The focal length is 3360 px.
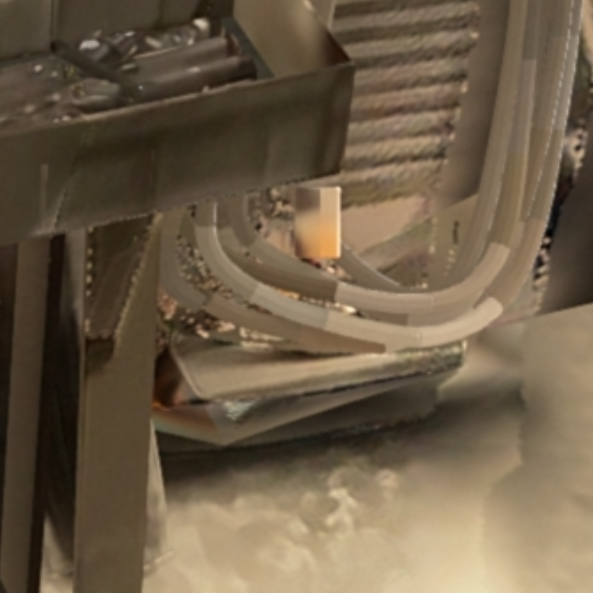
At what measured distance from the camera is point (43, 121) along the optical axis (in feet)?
5.518

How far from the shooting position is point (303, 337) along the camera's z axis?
276.5 cm

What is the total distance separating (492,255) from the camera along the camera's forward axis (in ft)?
9.094

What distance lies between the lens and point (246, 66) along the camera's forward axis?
1.732 m

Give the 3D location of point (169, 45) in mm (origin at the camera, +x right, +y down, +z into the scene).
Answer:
(-66, -131, 1750)

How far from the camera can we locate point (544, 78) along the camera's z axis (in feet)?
9.115

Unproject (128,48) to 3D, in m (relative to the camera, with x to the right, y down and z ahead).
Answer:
(-0.087, -0.128, 1.740)

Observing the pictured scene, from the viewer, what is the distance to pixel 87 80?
1697 mm

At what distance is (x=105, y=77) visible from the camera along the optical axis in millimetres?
1703

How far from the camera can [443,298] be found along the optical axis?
9.039 feet

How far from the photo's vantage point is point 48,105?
1699 mm
